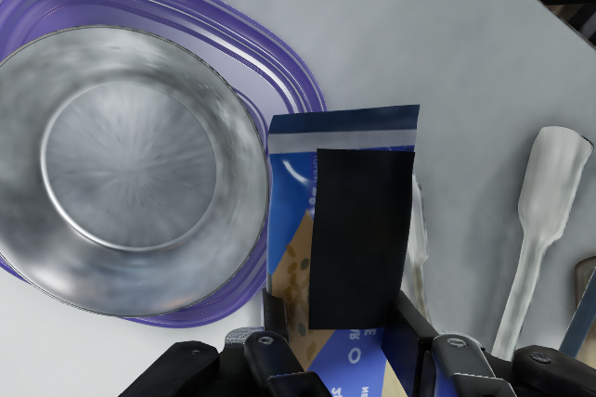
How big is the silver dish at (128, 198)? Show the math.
True size ≈ 13.3 cm
Edges: (3, 59), (227, 282)
Size in the image = √((227 − 3)² + (282 − 59)²) = 316 px
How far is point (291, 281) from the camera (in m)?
0.150
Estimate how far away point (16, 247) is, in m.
0.214
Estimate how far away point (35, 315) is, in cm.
26.2
